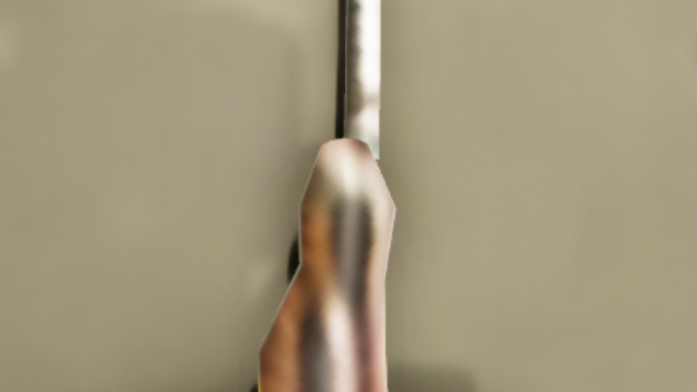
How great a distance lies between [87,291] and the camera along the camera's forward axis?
0.09m

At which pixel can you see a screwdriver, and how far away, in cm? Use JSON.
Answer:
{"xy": [338, 373], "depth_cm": 7.5}

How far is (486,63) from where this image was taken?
0.10 m

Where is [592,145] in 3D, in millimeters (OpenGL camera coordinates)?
(42, 8, -101)

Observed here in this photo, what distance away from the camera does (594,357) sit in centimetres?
10.0

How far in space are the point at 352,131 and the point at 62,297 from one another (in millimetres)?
57

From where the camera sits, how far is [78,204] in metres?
0.09

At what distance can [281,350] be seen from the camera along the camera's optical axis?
7.7 centimetres

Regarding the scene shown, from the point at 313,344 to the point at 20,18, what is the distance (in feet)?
0.25

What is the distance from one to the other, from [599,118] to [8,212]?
0.10 meters

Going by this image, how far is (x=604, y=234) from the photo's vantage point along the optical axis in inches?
3.97

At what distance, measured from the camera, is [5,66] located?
9.4 centimetres

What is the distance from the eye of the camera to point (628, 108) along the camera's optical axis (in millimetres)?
102

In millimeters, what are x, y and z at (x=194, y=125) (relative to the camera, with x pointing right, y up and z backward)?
(-27, 12, -96)

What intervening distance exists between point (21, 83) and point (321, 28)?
53mm
